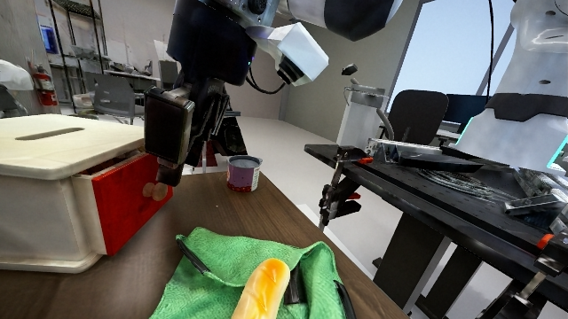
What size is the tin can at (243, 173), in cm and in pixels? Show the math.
Real size ≈ 6.0 cm
Edge pixels: (227, 173), (259, 174)
Size in the image = √((259 − 227)² + (174 − 173)²) = 32 px
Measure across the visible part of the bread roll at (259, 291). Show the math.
Real size ≈ 3.2 cm
Edge pixels: (245, 285), (281, 300)
Size in the image = √((281 − 245)² + (300 − 285)²) = 39 px
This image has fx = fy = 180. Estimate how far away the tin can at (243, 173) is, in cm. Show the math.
Depth = focal length × real size ÷ size in the image = 180 × 6.0 ÷ 32 = 33.8 cm
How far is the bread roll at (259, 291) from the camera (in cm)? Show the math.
Depth = focal length × real size ÷ size in the image = 180 × 3.2 ÷ 39 = 14.8 cm
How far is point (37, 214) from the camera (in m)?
0.15
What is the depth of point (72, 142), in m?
0.18
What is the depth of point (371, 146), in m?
0.47
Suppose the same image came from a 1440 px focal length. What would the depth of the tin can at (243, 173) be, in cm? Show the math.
Depth = focal length × real size ÷ size in the image = 1440 × 6.0 ÷ 32 = 270.0 cm
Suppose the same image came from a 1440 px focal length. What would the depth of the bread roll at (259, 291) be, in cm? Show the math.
Depth = focal length × real size ÷ size in the image = 1440 × 3.2 ÷ 39 = 118.2 cm
